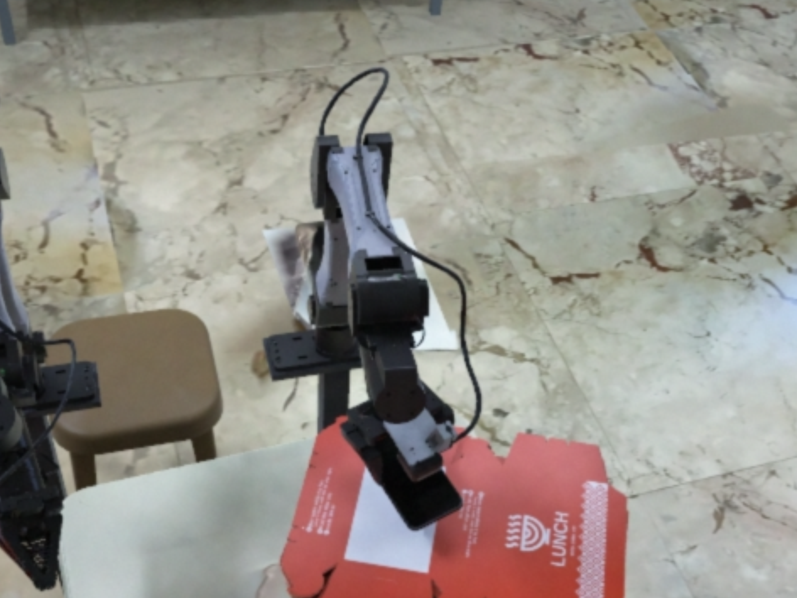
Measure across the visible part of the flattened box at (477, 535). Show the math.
Real size: about 41.1 cm
Endpoints: (293, 518), (624, 549)
Apparent size = sqrt((624 - 293)^2 + (549 - 518)^2) = 332 px
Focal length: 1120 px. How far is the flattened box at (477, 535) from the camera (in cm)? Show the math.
Distance = focal length * real size / apparent size = 1120 * 41.1 / 332 = 138.7 cm
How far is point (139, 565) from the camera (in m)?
1.45
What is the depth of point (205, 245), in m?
2.97
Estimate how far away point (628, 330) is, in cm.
289.6
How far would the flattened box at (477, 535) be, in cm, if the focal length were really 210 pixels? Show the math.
Distance = focal length * real size / apparent size = 210 * 41.1 / 332 = 26.0 cm
